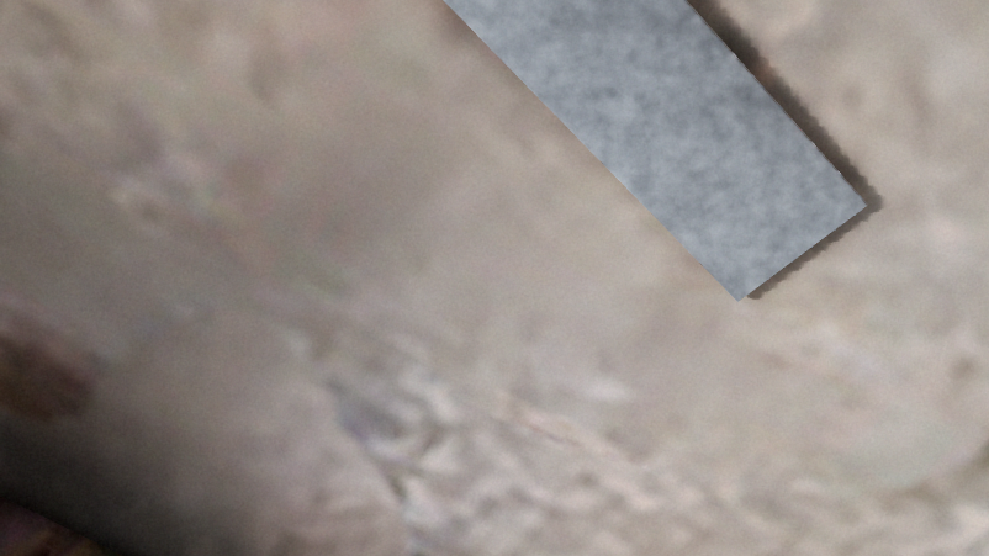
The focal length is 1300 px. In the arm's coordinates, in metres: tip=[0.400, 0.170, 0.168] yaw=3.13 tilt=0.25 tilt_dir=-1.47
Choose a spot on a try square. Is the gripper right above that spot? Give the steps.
Try square: pixel (604, 24)
Going straight down, the gripper lands at: (624, 79)
Error right in the image ≈ -0.003 m
Error up in the image ≈ 0.008 m
Image right, in the arm's axes = (cos(yaw), sin(yaw)) = (cos(3.13), sin(3.13)) = (-1.000, 0.012)
Image up, in the arm's axes = (-sin(yaw), cos(yaw)) = (-0.012, -1.000)
Move = error right * image right + error up * image up = -0.003 * (-1.000, 0.012) + 0.008 * (-0.012, -1.000) = (0.003, -0.008) m
Goal = tip + move = (0.400, 0.170) + (0.003, -0.008) = (0.403, 0.162) m
Length of the move = sqrt(0.003^2 + (-0.008)^2) = 0.009 m
Lined up (within 0.02 m)? 0.009 < 0.02, so yes
